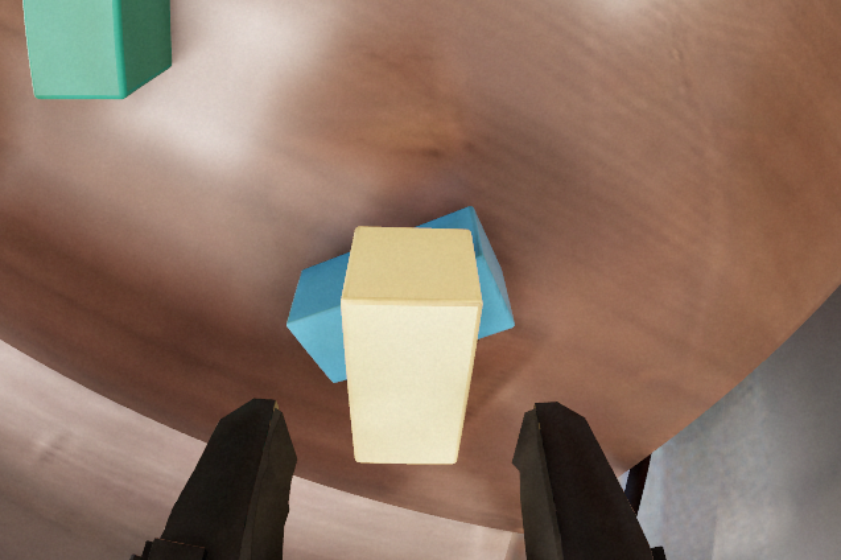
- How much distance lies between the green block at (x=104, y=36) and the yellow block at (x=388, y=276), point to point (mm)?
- Approximately 83 mm
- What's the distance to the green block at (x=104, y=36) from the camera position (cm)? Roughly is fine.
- Approximately 9 cm
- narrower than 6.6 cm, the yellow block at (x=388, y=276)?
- Yes
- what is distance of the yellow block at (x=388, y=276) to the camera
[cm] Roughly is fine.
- Approximately 11 cm
